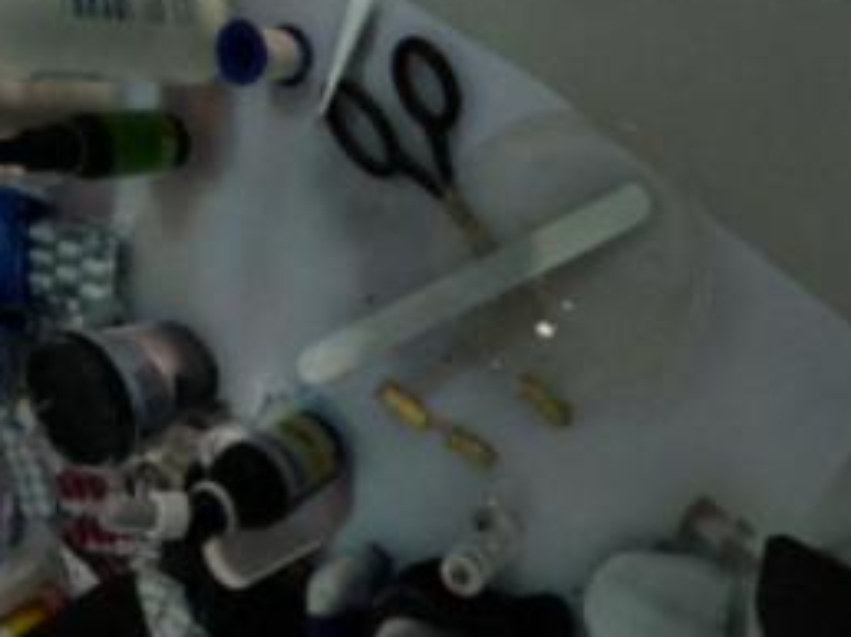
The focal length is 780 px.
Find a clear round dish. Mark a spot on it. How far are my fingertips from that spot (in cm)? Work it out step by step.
Where the fingertips would meet: pixel (453, 588), depth: about 11.4 cm
Clear round dish: pixel (565, 354), depth: about 34.7 cm
Ahead = object depth - fingertip depth = 34.7 - 11.4 = 23.3 cm
Right of the fingertips: about 5.0 cm
Down from the fingertips: about -3.1 cm
Distance = sqrt(ahead^2 + right^2 + down^2) = sqrt(23.3^2 + 5.0^2 + (-3.1)^2) = 24.0 cm
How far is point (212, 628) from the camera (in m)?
0.531
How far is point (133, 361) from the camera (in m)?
0.438
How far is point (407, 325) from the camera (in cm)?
34.4
